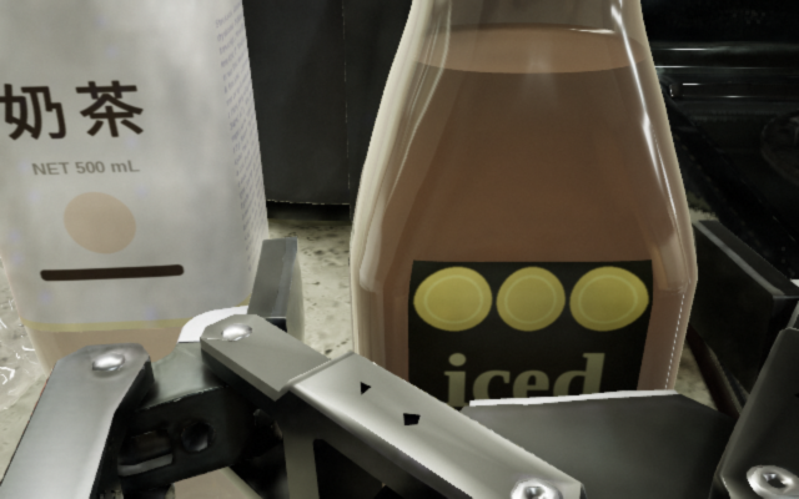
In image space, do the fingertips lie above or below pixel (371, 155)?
Below
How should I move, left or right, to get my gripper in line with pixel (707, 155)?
right
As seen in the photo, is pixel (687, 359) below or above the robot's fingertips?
Below
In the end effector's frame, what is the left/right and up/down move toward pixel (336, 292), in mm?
left by 40, then down by 93
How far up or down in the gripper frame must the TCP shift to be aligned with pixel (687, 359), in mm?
down by 93
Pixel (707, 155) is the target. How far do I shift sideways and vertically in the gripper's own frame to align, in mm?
right by 135, then down by 30
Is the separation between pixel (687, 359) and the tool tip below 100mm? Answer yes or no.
No
